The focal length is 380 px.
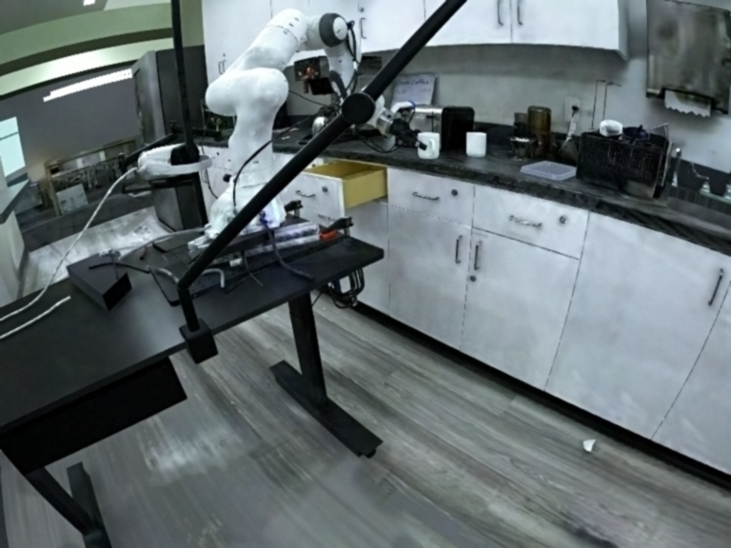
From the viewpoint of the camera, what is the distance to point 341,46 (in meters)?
1.018

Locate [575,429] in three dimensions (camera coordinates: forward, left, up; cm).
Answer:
(121.4, -81.0, -60.1)

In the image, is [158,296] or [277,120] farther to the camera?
[277,120]

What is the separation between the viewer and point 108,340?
0.623 meters

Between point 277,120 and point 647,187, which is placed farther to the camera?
point 277,120

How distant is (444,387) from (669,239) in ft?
3.409

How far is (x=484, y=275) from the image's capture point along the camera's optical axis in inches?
51.76

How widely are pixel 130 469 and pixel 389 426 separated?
103.0 cm

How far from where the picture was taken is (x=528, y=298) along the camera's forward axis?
120.7 cm

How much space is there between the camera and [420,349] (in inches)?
68.17

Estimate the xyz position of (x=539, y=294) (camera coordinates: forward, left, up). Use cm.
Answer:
(117.1, -58.2, -6.9)

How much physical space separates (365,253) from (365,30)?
1313mm

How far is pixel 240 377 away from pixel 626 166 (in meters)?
1.707

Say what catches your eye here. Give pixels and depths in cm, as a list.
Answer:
- cabinet door (506, 327): 131.9 cm

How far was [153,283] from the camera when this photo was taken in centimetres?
83.2

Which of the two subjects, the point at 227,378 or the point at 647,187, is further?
the point at 227,378

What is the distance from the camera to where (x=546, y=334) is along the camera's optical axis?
119.8 cm

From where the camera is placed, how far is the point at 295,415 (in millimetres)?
1404
